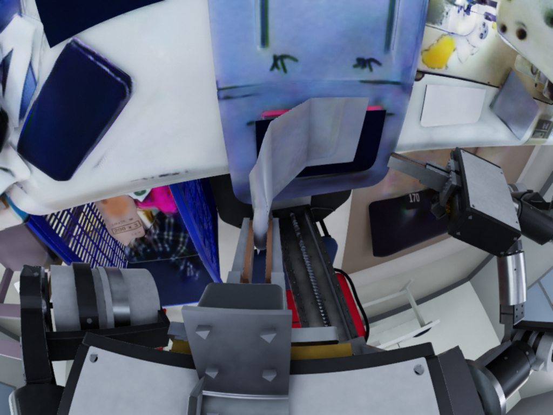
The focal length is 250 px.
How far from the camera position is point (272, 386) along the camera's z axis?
0.061m

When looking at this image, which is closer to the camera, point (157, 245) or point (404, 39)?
point (404, 39)

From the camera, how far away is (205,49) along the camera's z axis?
17.2 cm

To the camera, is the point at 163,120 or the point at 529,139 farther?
the point at 529,139

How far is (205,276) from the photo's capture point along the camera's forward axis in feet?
2.734

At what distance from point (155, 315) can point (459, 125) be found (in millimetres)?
454

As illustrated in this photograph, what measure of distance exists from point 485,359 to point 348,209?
1.281 meters

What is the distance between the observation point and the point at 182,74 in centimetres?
18.2

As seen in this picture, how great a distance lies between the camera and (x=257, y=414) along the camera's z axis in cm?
5.7

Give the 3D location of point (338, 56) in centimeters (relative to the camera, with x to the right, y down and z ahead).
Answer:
(5.7, -13.7, 19.4)

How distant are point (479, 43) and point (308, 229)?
754 millimetres

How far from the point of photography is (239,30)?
0.538 feet

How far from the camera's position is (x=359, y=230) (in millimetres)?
1770

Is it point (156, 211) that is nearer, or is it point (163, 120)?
point (163, 120)

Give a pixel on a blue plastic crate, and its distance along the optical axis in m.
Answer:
[177, 290], 0.806 m

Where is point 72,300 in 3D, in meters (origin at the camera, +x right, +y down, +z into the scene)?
(-0.177, 0.081, 0.157)

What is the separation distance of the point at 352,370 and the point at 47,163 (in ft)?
1.046

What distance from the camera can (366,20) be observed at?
170 millimetres
